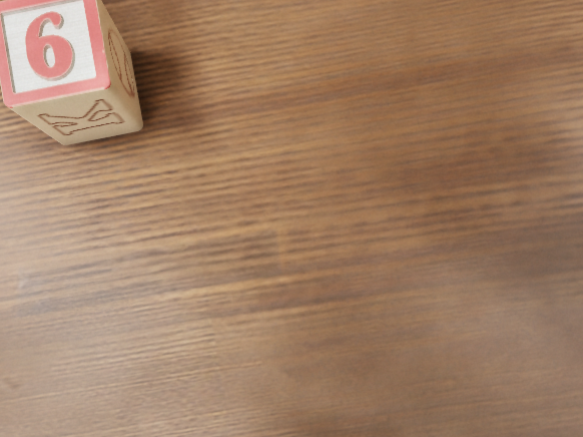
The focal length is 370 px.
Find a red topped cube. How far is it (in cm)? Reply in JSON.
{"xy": [43, 47], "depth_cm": 10.1}
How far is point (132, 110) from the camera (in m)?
0.12
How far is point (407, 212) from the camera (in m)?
0.13
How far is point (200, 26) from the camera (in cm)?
13.1
